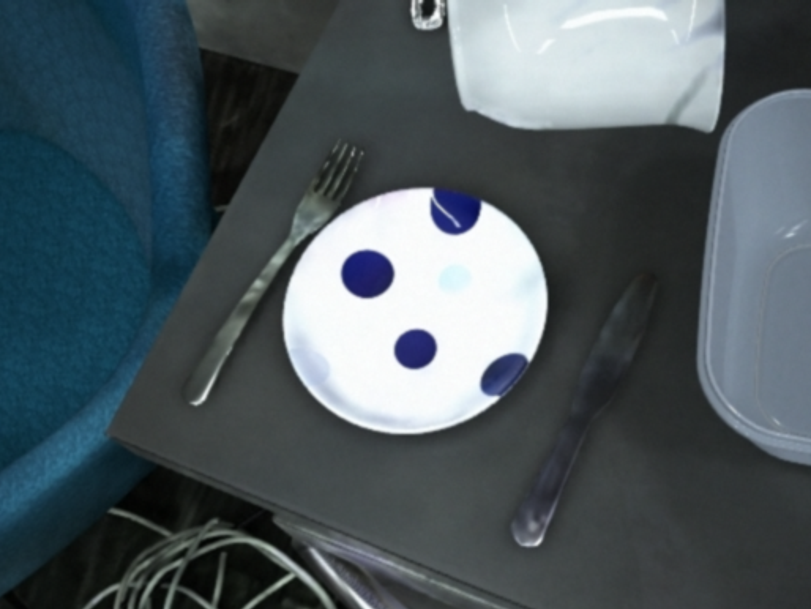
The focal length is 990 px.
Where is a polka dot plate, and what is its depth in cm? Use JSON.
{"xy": [426, 347], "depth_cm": 52.0}
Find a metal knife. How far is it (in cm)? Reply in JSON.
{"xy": [597, 376], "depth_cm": 50.5}
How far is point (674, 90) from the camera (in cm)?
35.6
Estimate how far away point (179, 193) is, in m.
0.725
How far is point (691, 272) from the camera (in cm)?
52.4
